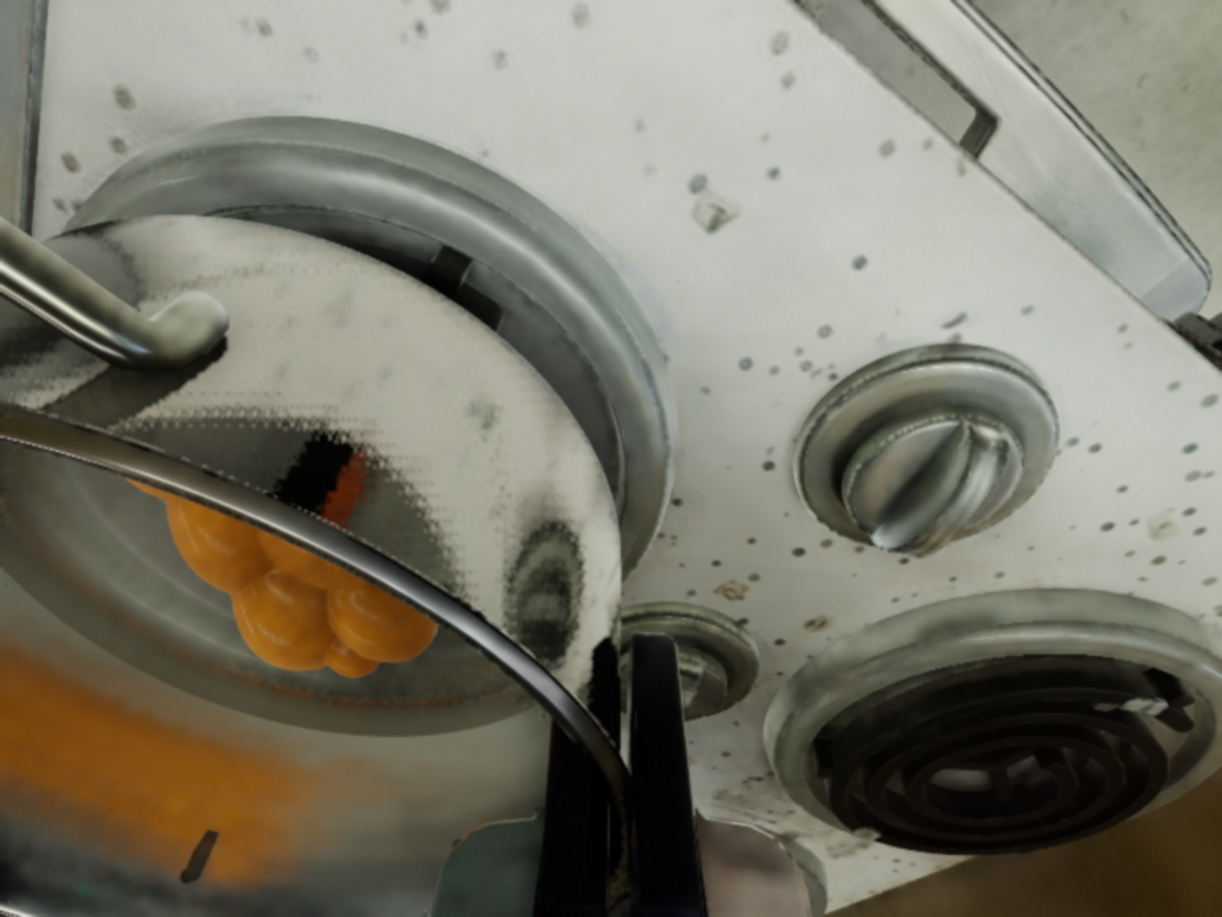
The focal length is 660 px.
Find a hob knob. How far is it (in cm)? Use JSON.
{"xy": [899, 491], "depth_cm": 13.8}
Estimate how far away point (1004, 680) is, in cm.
17.1
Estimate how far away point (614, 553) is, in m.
0.107
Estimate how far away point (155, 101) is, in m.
0.110
